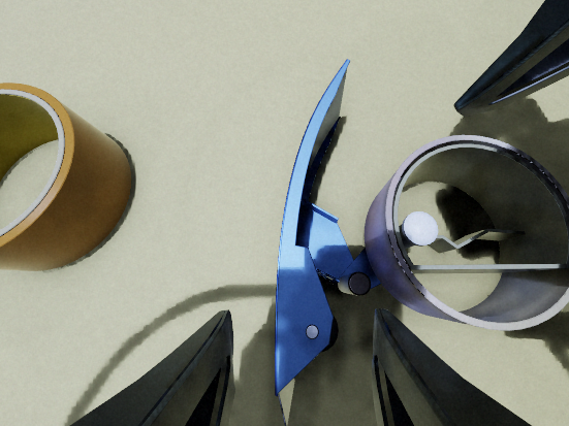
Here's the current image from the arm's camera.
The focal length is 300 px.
Input: Is the pointing axis of your fingers within 5 cm of the pale hollow cylinder at 545,289? True or false?
Output: false
Input: For a straight-on approach to the brown tape roll at 93,193, what lateral and vertical repositioning does the gripper need first? (in cm) Tell me briefly.
Output: Just 10.7 cm left and 1.6 cm up.
Input: If I'm looking through this camera, how far away is the brown tape roll at 93,193? (in cm) Answer in a sentence.
Output: That's 15.3 cm.
Input: The distance from the gripper fingertips to the blue curved panel at 314,329 is what? (in cm) Tell me briefly.
Output: My estimate: 1.9 cm.
Input: Is the spot at pixel 162,294 within 4 cm of the gripper's line of approach? True or false?
Output: false
Input: In a straight line, how far is the spot at pixel 58,71 from the fingertips? (in cm) Tell me briefly.
Output: roughly 24.8 cm
Input: from the fingertips, is the spot at pixel 421,143 under 6.1 cm away
True or false?
Output: false
